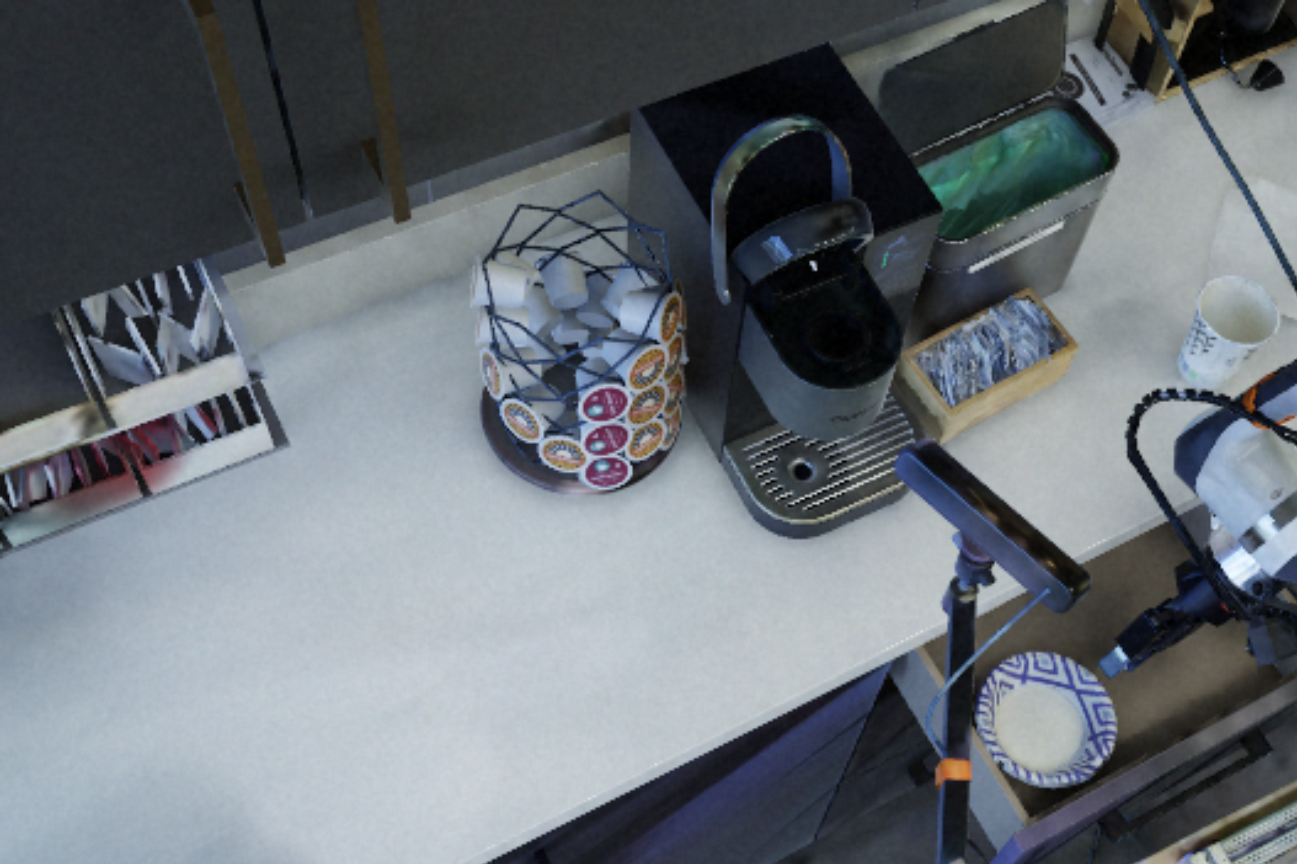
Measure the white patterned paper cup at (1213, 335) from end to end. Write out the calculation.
Physical size ≈ 12.7 cm
Edges: (1179, 368), (1263, 288)
Size in the image = √((1263 − 1179)² + (368 − 288)²) = 116 px
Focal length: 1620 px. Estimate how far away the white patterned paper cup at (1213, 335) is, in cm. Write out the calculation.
Distance from the camera = focal length × physical size ÷ size in the image = 1620 × 12.7 ÷ 116 = 177.4 cm
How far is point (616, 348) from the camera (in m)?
1.483
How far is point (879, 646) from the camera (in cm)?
160.1
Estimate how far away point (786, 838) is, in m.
2.155
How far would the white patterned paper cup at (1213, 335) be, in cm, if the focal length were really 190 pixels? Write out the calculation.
Distance from the camera = focal length × physical size ÷ size in the image = 190 × 12.7 ÷ 116 = 20.8 cm
